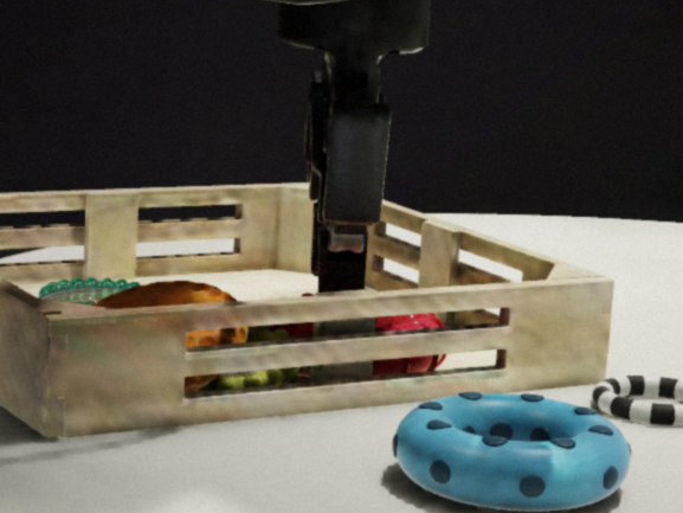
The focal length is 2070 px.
From the camera's viewpoint, is the striped ring near [668, 388] closer in than the blue ring near [545, 469]? (yes/no)

no

the depth at the spot at pixel [340, 374] in inches? Number only.

37.9

Check: the wooden box near [47, 364] nearer than 80 inches to camera? (yes/no)

yes

Please compute the straight-line distance between the striped ring near [668, 388] and the wooden box near [47, 364]. Use inches. Number only.

12.4

